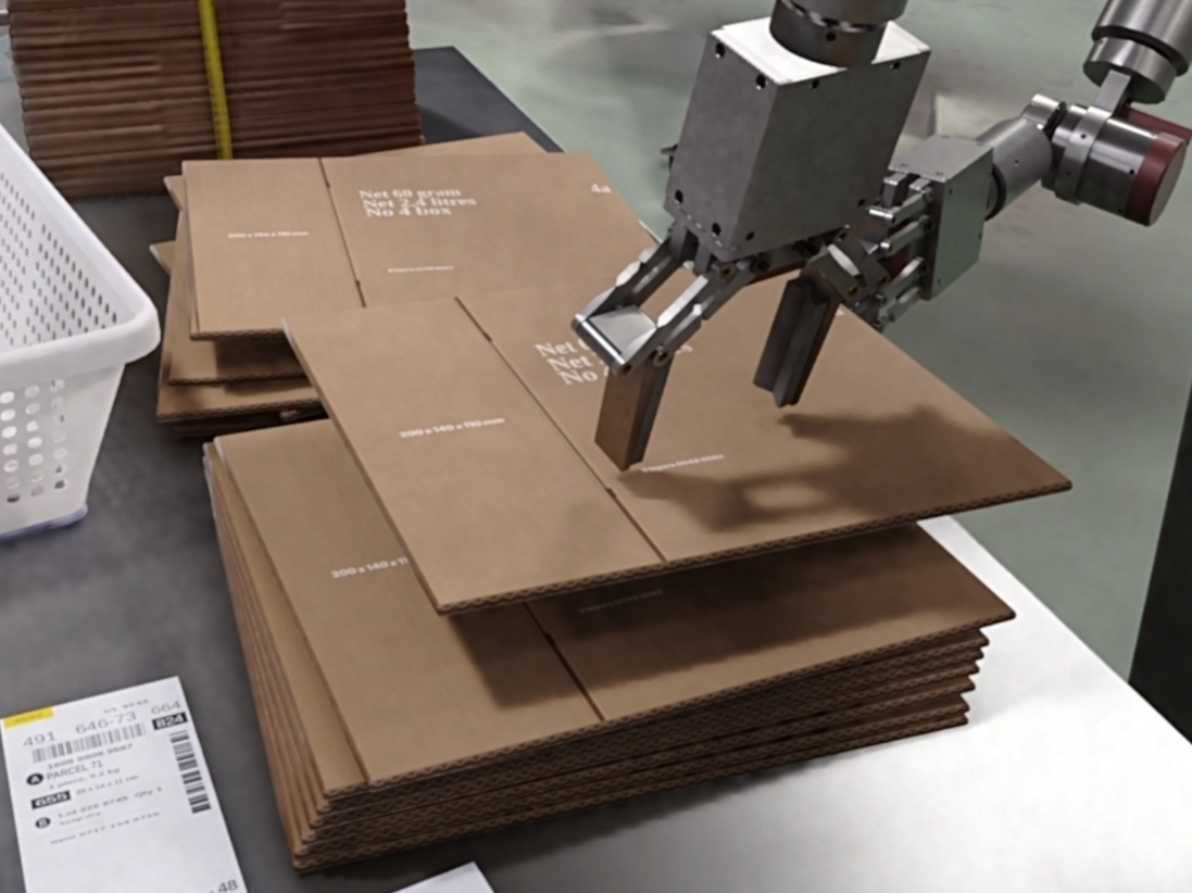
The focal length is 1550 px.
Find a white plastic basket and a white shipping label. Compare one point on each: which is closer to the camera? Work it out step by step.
White plastic basket: pixel (87, 375), depth ≈ 76.2 cm
White shipping label: pixel (103, 777), depth ≈ 64.5 cm
Depths: 64.5 < 76.2
Answer: white shipping label
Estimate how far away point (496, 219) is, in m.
1.037
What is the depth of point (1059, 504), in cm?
219.8
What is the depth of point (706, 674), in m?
0.640
